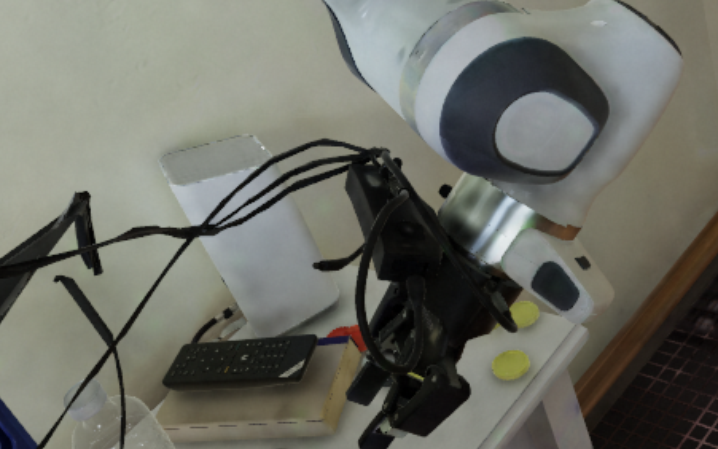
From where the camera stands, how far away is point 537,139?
483 millimetres

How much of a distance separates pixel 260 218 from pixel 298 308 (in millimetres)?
115

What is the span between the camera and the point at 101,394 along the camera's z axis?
22.78 inches

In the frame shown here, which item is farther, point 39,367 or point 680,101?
point 680,101

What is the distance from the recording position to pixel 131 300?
34.62 inches

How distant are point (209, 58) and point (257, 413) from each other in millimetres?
384

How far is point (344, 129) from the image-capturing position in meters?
1.04

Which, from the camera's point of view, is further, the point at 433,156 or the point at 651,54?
the point at 433,156

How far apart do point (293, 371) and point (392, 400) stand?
0.554ft

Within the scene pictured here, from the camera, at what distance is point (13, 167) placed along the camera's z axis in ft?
2.54

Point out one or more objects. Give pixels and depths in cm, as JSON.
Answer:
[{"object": "black remote", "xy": [226, 373], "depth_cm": 78.8}]

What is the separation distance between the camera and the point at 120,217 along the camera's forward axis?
855 millimetres

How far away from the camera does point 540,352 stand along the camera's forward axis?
74.2 centimetres

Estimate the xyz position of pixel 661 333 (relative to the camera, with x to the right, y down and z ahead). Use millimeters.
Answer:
(554, 201, 1569)

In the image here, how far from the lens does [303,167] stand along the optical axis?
2.066 ft

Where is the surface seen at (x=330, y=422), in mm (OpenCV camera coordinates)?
(-26, 177, 742)

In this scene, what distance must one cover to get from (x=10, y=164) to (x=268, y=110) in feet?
0.99
